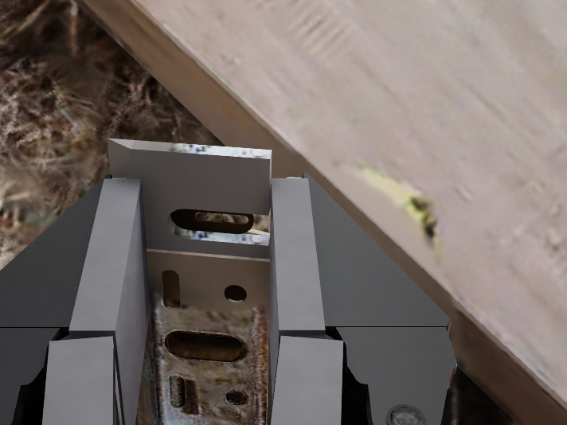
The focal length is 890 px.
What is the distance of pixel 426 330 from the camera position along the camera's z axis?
11.8 cm

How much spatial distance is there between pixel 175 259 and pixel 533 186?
0.141 metres

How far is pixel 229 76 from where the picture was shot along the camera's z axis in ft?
0.866

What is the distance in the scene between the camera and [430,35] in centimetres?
27.0

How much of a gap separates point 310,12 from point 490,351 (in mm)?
114

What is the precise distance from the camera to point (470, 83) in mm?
267

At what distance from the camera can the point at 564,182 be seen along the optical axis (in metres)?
0.261

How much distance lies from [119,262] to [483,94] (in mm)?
168

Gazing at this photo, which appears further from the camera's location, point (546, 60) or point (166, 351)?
point (546, 60)

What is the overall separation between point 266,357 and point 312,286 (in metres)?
0.044

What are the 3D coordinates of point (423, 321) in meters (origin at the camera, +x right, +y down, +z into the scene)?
(0.018, 0.014, 0.119)

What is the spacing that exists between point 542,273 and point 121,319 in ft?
0.536

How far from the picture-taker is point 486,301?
0.824ft

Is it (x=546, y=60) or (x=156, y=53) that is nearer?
(x=546, y=60)

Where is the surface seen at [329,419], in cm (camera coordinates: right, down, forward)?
(0.5, 2.4, 10.4)

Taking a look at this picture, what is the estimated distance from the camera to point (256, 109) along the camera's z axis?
0.859 feet

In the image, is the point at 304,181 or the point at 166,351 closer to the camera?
the point at 304,181

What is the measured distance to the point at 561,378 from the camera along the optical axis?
0.247m

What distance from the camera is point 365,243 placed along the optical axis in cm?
13.2

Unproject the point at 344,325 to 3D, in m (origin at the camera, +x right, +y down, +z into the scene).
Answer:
(0.008, 0.015, 0.118)

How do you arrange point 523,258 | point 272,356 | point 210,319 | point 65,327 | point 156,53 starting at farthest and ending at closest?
point 156,53 > point 523,258 > point 210,319 > point 272,356 > point 65,327

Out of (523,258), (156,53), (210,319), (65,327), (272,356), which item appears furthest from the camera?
(156,53)
